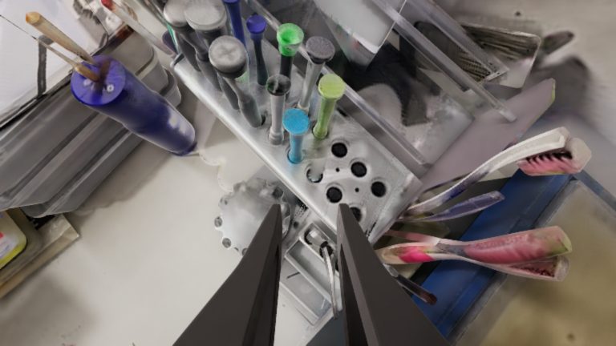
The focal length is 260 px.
Would you say the blue tool holder at pixel 127,98 lies more than 0.08 metres from where the camera is?
Options: No | Yes
-> Yes
Tell me how far into the scene the blue screwdriver at pixel 297,127 sits, measured from the camera.
Options: 0.128 metres | 0.233 metres
-> 0.128 metres
What distance separates the dark capped screwdriver at pixel 322,54 from the camera?
Options: 0.412 metres | 0.135 metres | 0.236 metres | 0.722 metres
-> 0.135 metres
Can you measure the blue tool holder at pixel 127,98 to the blue screwdriver at pixel 297,127?
Options: 0.130 metres | 0.091 metres
-> 0.130 metres
Pixel 130,291 or pixel 487,287: which one is farther away from the camera?
Options: pixel 130,291 | pixel 487,287
-> pixel 130,291
